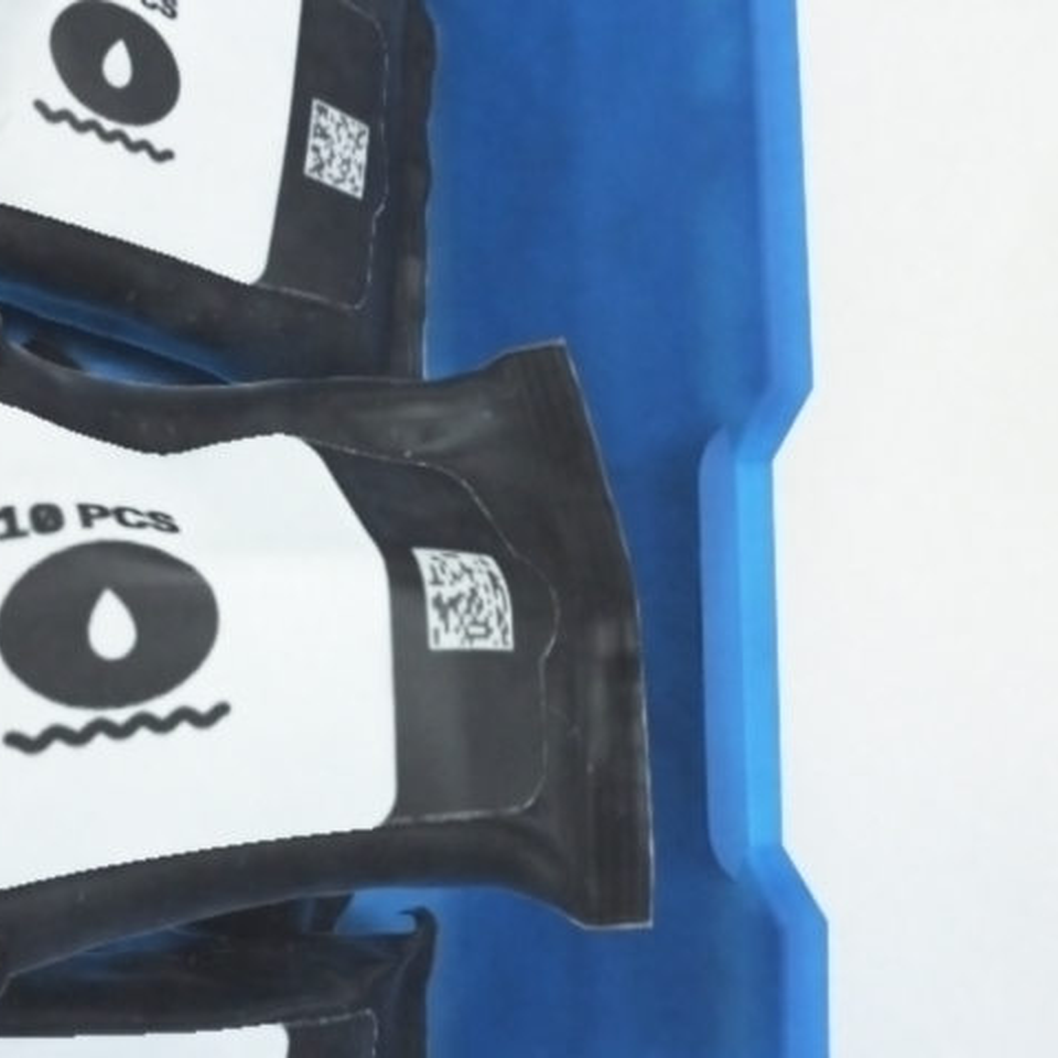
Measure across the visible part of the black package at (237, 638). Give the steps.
Real span ≈ 6.4 cm
Edge pixels: (236, 386), (240, 907)
Span in the image = √((240 - 236)² + (907 - 386)²) = 521 px
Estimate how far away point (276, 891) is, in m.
0.19
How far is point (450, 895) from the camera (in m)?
0.32
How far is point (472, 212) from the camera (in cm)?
32.3
